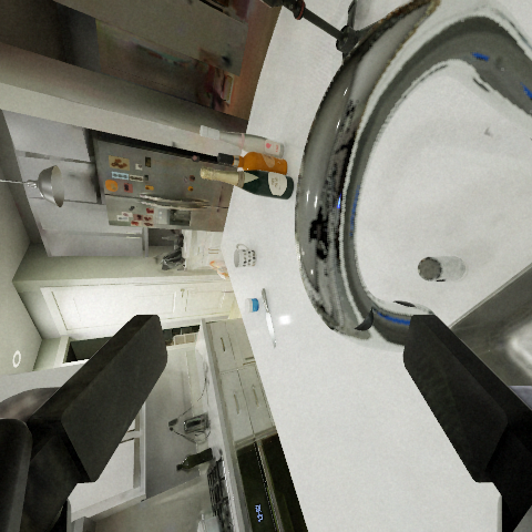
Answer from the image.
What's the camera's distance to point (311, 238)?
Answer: 124 millimeters.
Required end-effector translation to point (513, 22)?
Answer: Right by 133 millimeters, up by 136 millimeters, forward by 100 millimeters.
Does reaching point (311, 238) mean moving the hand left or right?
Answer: Right.
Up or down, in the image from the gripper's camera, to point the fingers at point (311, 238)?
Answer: Up.
